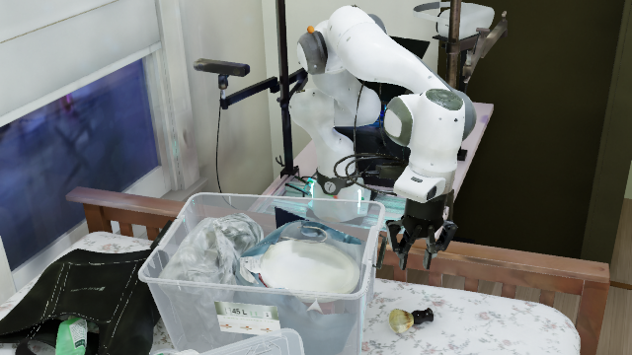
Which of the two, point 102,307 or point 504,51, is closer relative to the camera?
point 102,307

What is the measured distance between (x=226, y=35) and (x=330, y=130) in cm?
124.0

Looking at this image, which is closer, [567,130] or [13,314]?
[13,314]

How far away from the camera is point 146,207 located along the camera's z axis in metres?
2.11

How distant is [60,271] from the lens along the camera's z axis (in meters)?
1.86

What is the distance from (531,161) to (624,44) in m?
0.62

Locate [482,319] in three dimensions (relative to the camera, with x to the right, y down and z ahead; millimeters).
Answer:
(419, 360, 1758)

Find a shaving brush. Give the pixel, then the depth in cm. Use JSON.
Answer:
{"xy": [402, 324], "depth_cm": 172.7}

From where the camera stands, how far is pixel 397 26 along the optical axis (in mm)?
3032

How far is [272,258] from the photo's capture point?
68.71 inches

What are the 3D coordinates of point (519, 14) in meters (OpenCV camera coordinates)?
(0.816, -0.654, 2.789)

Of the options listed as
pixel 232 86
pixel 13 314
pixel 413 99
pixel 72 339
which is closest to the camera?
pixel 413 99

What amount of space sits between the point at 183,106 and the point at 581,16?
5.219 ft

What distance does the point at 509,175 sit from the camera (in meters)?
3.12

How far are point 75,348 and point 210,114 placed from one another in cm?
151.5

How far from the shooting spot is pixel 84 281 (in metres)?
1.80

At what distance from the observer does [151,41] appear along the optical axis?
8.352 feet

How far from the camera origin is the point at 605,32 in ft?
8.82
